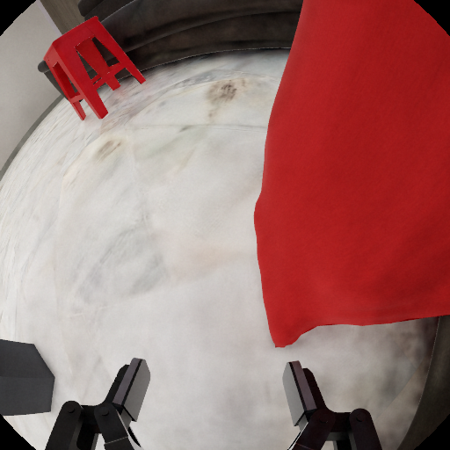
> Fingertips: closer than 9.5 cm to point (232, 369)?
No.
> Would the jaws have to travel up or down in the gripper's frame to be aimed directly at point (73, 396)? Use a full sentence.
In the gripper's frame, pointing straight at point (73, 396) requires the gripper to move down.
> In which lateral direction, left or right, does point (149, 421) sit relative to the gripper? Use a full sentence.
To line up with point (149, 421), the gripper must shift left.
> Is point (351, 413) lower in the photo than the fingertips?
Yes.
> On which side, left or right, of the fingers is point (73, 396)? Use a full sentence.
Point (73, 396) is positioned to the gripper's left.
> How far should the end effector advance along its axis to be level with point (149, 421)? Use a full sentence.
Looking down the gripper's axis, the fingertips are behind point (149, 421) by 4.4 cm.
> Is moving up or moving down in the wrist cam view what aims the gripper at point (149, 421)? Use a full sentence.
To point right at point (149, 421), the image-frame shift for the gripper is down.
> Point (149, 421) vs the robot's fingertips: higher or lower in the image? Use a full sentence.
In the image, point (149, 421) appears lower than the robot's fingertips.
